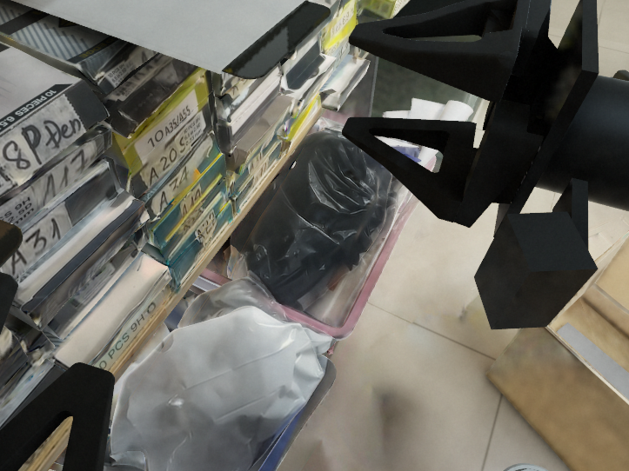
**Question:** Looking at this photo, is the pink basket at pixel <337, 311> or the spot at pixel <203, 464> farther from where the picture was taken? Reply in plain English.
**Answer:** The pink basket at pixel <337, 311>.

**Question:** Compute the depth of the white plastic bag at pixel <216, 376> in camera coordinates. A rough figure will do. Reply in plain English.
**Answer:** It's about 0.51 m away.

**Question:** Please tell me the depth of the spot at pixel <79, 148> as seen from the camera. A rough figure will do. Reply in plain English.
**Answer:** About 0.26 m.

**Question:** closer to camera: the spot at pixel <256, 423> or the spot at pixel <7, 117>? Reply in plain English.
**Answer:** The spot at pixel <7, 117>.

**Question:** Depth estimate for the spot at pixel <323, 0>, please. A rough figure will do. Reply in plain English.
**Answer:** It's 0.46 m away.

